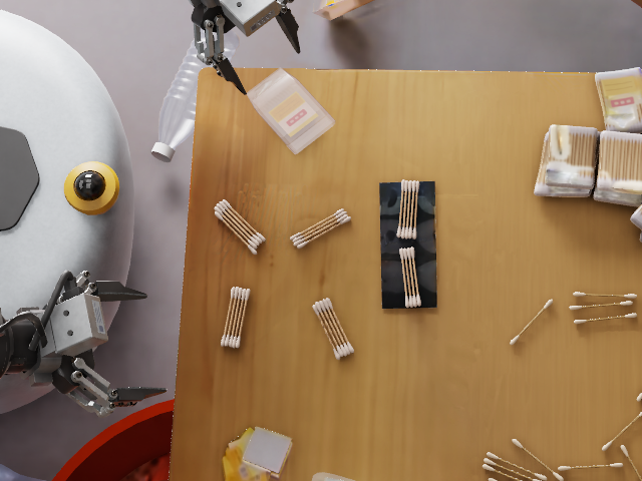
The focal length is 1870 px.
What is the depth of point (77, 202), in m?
2.382
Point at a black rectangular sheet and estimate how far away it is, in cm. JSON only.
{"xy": [425, 200], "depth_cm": 209.1}
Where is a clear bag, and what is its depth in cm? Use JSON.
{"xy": [289, 94], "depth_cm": 213.2}
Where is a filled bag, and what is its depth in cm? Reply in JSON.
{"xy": [570, 173], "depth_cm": 206.3}
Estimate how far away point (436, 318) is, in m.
2.048
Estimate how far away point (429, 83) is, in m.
2.140
